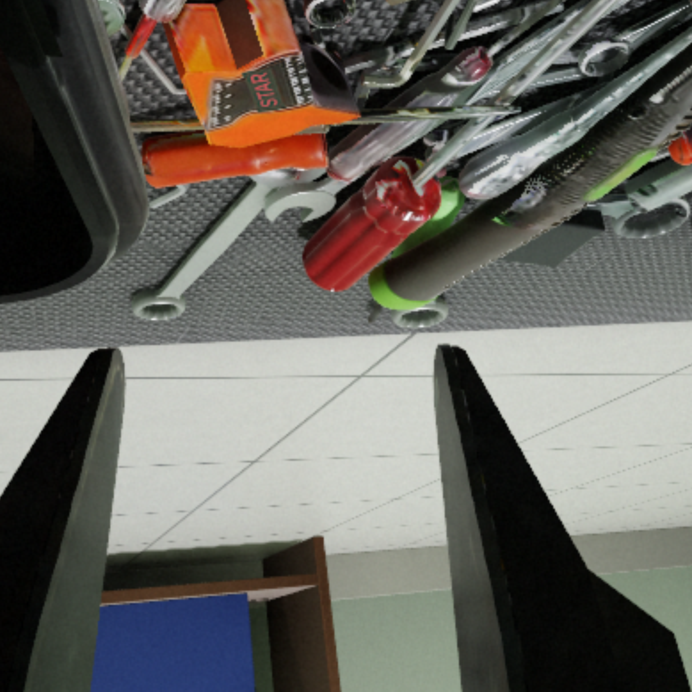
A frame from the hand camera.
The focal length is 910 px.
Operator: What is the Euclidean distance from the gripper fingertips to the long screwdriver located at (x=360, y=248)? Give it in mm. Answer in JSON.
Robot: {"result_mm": 303}
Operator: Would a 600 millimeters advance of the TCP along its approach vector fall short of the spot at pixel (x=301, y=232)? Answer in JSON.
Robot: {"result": false}
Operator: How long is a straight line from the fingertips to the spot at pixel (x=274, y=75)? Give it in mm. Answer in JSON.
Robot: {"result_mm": 199}
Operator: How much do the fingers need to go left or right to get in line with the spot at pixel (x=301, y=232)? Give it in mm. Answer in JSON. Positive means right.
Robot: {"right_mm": 3}
